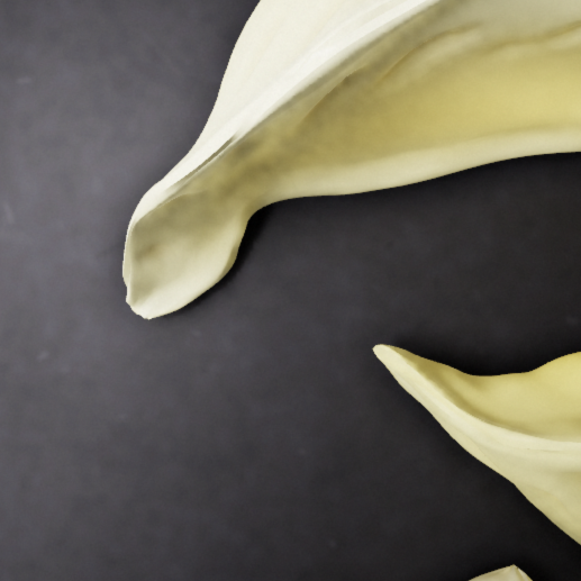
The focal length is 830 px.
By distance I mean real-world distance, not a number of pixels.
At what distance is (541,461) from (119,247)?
0.05 metres

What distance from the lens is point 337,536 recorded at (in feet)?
0.29

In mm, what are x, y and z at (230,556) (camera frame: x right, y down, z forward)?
(-6, 28, 88)

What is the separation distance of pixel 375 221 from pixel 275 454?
2.7cm

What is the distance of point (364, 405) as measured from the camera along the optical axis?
0.09 meters

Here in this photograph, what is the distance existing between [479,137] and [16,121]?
0.162 feet

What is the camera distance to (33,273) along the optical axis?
0.09 m

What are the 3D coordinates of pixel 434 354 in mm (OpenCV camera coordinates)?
(15, 7, 87)

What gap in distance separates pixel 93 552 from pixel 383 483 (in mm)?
32

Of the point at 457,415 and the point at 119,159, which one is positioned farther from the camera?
the point at 119,159

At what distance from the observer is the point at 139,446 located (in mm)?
89

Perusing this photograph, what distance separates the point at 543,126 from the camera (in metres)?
0.08

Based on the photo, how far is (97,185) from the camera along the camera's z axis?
0.09m

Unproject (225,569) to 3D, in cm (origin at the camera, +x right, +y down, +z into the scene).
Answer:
(-0.7, 3.0, 8.8)

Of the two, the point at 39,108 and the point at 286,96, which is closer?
the point at 286,96

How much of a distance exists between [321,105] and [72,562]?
0.184 ft

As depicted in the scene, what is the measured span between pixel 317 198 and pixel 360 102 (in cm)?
2.1

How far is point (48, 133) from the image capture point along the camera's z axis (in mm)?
91

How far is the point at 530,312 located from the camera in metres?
0.09

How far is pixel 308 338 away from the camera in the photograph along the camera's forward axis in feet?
0.29

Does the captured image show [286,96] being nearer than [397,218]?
Yes
